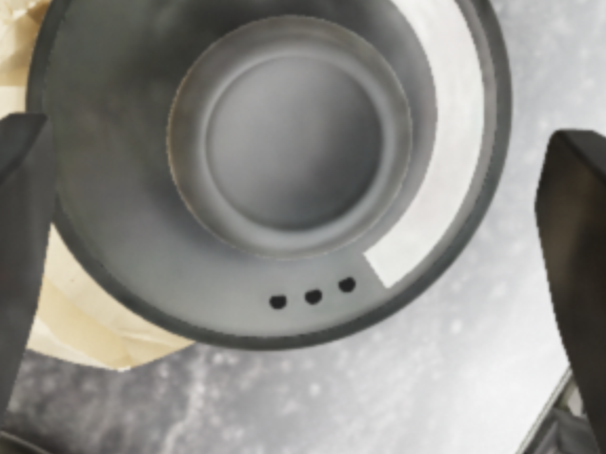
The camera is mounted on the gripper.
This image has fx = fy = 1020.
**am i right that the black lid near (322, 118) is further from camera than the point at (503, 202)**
No.

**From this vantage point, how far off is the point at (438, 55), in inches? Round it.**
7 inches.

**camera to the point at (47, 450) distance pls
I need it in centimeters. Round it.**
21 centimeters.

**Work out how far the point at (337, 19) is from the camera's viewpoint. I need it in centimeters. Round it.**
16 centimeters.

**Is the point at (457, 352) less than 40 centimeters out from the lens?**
Yes.

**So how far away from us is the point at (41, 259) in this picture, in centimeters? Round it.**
10 centimeters.

